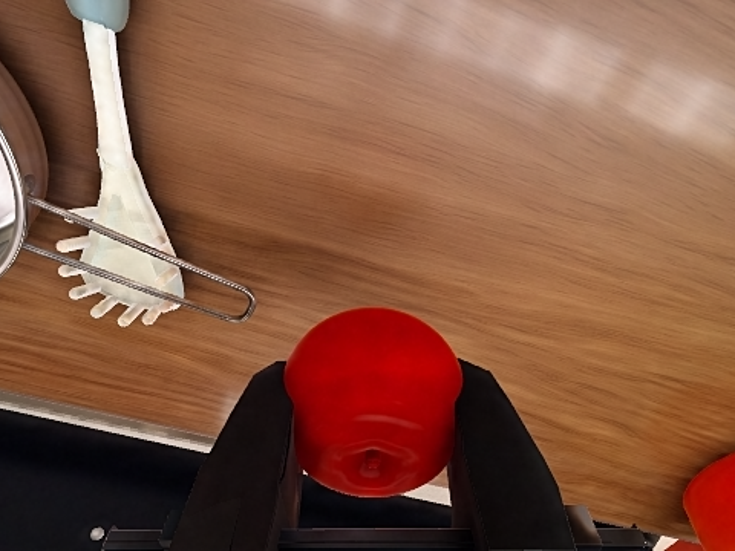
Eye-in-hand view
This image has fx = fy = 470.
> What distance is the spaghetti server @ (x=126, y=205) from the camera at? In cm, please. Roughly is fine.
Somewhere near 15 cm.
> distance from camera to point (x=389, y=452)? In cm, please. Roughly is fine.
That's 10 cm.
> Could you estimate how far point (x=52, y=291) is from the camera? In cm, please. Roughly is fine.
About 18 cm.
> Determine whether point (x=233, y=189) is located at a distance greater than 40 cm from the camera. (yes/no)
No.
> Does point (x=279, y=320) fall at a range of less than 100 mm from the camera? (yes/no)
No.
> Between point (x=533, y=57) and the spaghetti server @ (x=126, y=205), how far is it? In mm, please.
Roughly 131 mm in a straight line.
